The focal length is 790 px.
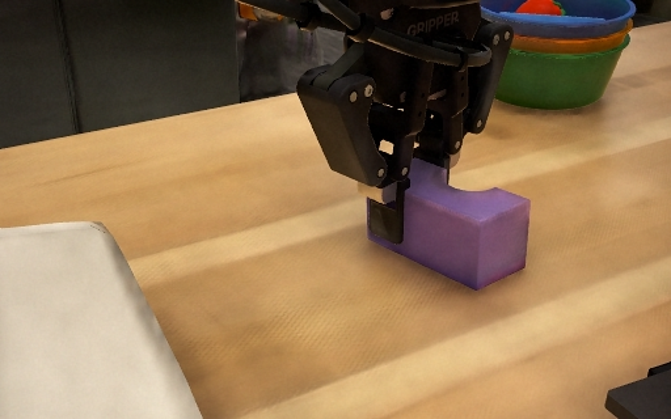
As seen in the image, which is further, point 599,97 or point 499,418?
point 599,97

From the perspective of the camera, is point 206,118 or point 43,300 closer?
point 43,300

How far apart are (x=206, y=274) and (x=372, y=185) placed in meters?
0.10

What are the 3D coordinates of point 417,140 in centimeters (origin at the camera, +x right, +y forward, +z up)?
(4.4, 42.0, 3.7)

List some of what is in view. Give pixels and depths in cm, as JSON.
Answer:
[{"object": "orange bowl", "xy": [599, 45], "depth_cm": 55.3}, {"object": "green bowl", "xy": [556, 91], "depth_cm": 57.0}, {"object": "purple block", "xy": [467, 240], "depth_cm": 37.4}]

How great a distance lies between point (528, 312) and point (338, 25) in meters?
0.18

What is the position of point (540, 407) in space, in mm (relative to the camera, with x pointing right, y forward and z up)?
(82, 315, -79)

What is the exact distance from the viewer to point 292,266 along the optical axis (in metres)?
0.40

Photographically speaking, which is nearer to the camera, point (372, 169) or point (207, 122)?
point (372, 169)

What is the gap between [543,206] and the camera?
0.46 metres

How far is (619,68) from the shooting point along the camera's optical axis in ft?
2.18

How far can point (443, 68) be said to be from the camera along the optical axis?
38.0 cm

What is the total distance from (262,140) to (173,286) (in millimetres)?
173

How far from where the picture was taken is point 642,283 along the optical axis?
1.282 feet

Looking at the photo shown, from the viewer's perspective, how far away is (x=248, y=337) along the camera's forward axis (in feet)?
1.16

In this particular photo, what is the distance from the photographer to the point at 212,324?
361mm

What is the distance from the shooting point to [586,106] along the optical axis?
591 mm

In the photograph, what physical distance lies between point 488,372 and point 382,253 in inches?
3.97
